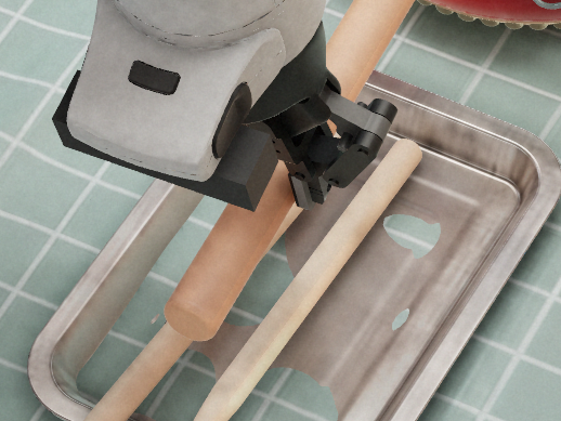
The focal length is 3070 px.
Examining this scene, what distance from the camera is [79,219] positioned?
1.545m

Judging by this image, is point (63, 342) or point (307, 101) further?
point (63, 342)

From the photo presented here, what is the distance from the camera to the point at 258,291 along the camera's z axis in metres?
1.514

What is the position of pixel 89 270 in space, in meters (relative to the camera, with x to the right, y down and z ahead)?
(-0.094, 0.029, 1.507)

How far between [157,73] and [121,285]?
0.922 feet

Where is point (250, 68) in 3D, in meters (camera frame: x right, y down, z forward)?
(-0.012, -0.058, 1.248)

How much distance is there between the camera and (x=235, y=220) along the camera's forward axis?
1.410m

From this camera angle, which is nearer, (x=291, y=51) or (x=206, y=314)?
(x=291, y=51)

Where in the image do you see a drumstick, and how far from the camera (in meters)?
[161, 363], 1.458 meters

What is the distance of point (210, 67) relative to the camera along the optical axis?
1244 mm

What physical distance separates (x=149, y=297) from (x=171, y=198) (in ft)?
0.177

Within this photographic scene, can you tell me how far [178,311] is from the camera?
1.384 meters

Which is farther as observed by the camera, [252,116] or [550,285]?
[550,285]

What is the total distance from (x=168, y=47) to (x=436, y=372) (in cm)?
28.2

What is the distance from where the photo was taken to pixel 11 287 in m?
1.521

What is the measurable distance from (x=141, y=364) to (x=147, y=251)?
8.7 centimetres

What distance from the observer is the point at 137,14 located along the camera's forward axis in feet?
4.071

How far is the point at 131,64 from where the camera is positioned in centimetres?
125.3
